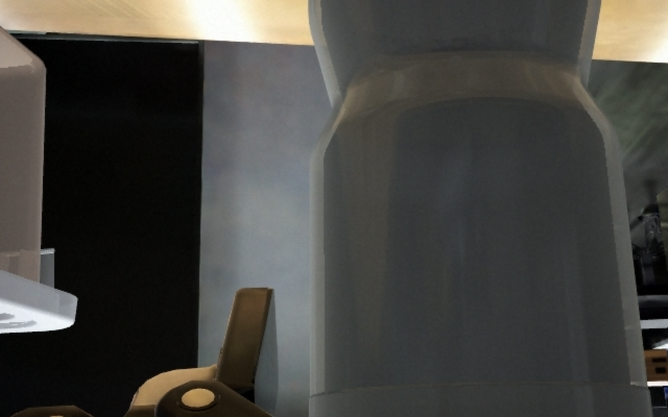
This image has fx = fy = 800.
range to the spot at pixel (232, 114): 4.3 ft
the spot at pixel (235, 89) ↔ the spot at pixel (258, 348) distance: 4.0 ft
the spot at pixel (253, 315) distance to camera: 0.5 ft
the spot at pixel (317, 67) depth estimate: 4.8 ft
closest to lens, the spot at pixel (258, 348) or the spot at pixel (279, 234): The spot at pixel (258, 348)
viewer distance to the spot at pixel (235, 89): 4.3 ft
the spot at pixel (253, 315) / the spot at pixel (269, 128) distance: 4.0 ft
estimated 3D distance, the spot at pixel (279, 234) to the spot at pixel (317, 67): 1.1 ft
